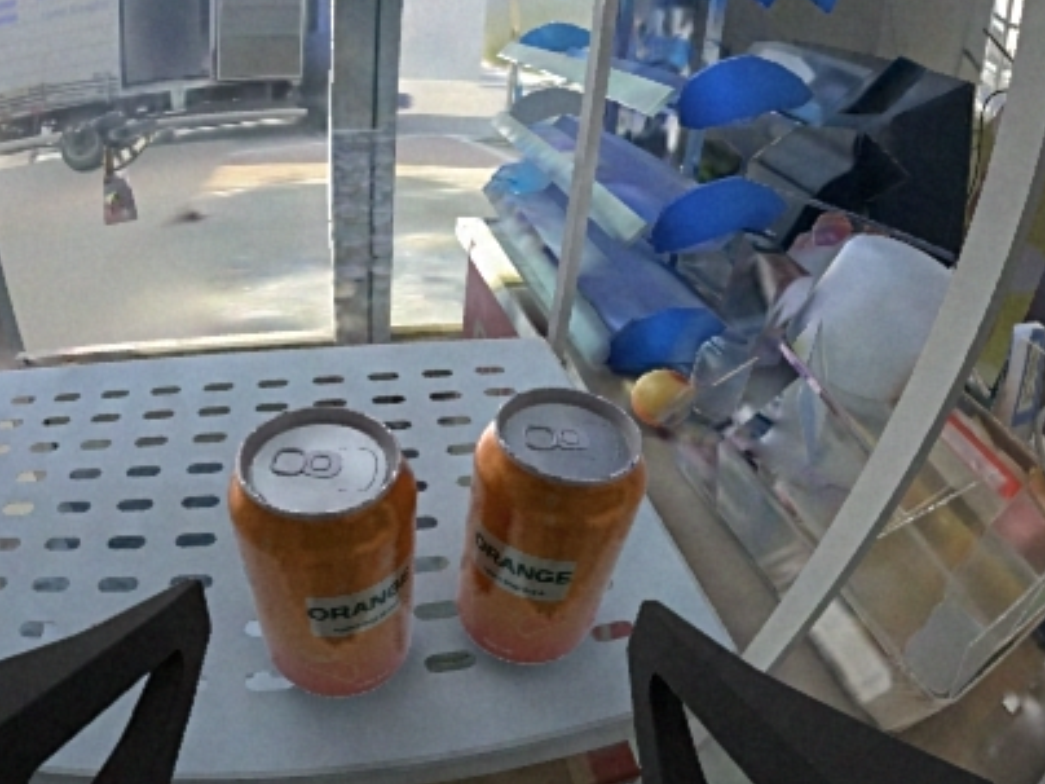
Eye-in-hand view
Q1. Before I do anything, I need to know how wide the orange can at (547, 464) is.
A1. About 6.0 cm.

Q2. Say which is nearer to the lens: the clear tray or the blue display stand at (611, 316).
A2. The clear tray.

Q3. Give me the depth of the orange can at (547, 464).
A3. About 20.1 cm.

